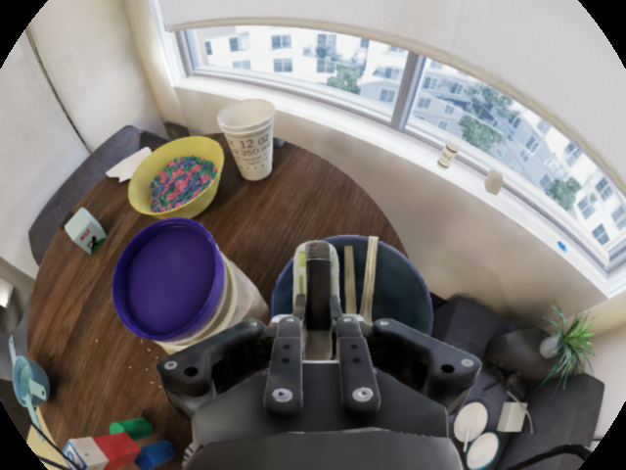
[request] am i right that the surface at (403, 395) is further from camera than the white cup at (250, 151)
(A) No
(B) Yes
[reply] A
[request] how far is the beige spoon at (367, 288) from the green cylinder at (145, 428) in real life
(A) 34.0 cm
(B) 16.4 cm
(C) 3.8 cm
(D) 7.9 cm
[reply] A
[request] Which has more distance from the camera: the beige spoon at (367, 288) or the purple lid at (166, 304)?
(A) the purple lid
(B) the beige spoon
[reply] B
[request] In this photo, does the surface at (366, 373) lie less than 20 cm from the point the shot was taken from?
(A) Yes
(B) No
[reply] A
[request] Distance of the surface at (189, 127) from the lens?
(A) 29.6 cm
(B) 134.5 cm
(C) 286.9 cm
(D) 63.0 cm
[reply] B
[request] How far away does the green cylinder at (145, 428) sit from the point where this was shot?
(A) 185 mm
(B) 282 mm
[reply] A
